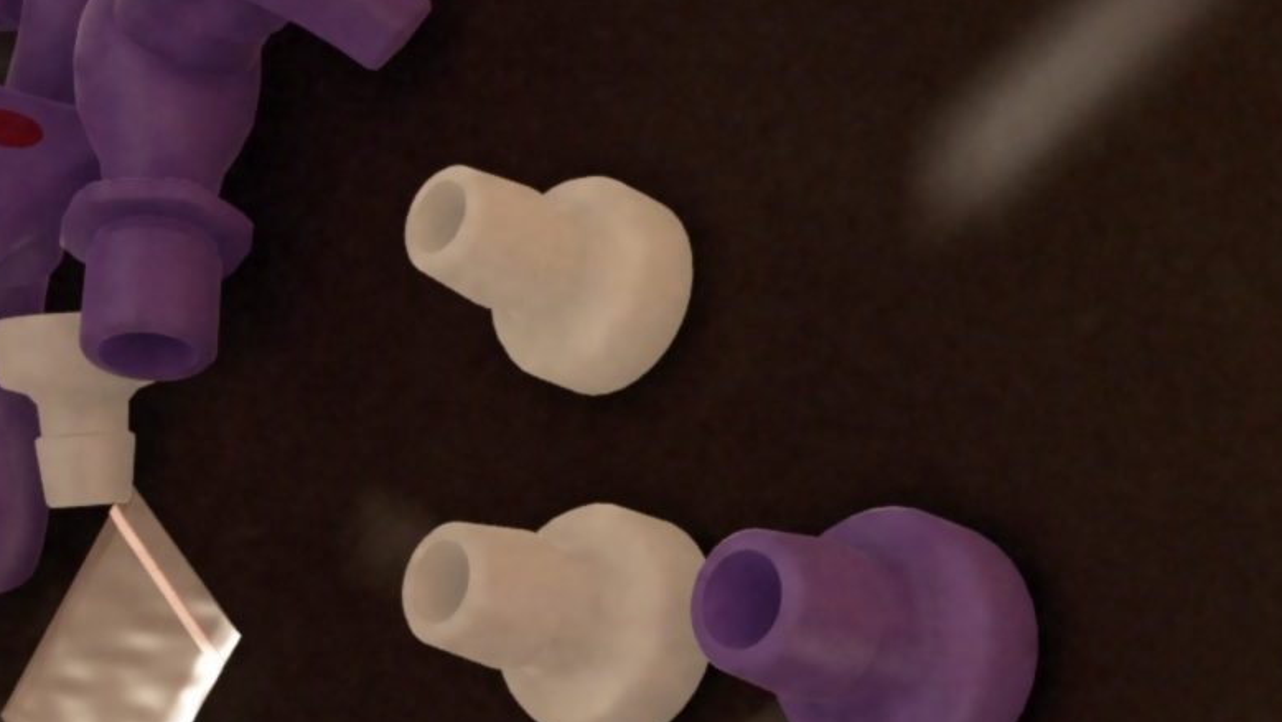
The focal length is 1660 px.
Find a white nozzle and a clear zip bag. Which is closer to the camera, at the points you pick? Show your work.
White nozzle: at (584, 307), depth ~ 18.5 cm
Clear zip bag: at (140, 642), depth ~ 24.2 cm
Compare the depths: 18.5 < 24.2
Closer to the camera: white nozzle
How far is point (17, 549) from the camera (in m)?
0.26
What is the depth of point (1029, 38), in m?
0.17
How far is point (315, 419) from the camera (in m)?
0.23
